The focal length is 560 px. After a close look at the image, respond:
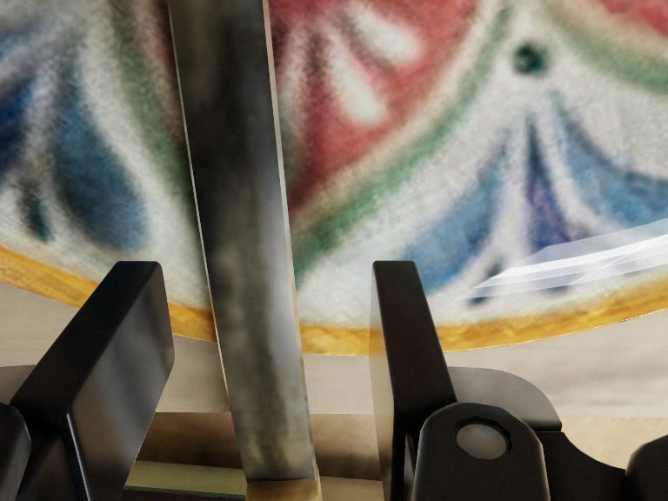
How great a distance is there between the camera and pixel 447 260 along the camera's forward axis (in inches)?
4.37

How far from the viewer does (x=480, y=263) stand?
111 mm

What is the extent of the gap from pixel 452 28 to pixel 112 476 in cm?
8.4

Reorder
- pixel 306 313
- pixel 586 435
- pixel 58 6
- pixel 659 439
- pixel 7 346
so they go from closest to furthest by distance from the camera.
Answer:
pixel 659 439, pixel 58 6, pixel 306 313, pixel 7 346, pixel 586 435

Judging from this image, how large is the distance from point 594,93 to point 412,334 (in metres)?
0.056

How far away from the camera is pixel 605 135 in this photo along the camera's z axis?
0.100m

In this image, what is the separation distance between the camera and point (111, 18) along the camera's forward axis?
9.0cm

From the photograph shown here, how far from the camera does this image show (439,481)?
0.049 meters

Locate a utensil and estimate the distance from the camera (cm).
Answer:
(252, 160), 8.8 cm

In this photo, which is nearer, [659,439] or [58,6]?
[659,439]

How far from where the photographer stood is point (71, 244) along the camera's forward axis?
0.348 ft

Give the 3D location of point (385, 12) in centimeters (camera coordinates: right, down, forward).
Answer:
(0.8, -3.8, 9.1)

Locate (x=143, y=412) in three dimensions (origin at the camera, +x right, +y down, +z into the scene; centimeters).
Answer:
(-2.9, 2.5, 8.6)

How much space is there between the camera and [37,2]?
87mm

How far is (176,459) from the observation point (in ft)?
0.957

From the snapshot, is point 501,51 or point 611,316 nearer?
point 501,51

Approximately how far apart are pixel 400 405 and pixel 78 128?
0.236 ft

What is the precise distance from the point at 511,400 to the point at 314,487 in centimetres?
9.3
